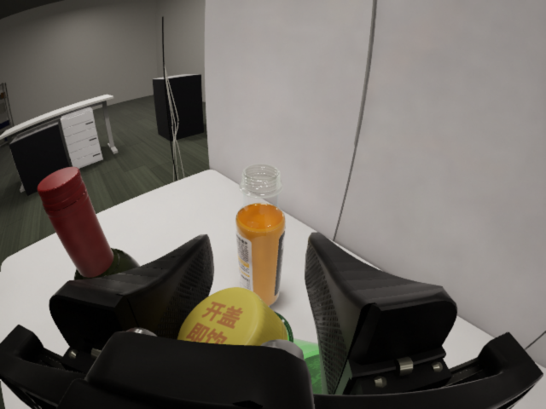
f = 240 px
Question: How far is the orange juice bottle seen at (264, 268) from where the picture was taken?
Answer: approximately 259 millimetres

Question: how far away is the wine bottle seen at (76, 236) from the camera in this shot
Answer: approximately 108 millimetres

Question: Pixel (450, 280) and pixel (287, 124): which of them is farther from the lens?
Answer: pixel (287, 124)

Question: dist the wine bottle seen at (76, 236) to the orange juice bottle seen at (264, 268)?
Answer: approximately 190 millimetres

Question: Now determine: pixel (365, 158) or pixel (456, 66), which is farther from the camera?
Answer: pixel (365, 158)

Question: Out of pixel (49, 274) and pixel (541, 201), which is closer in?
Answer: pixel (541, 201)

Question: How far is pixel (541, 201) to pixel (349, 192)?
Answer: approximately 278 millimetres

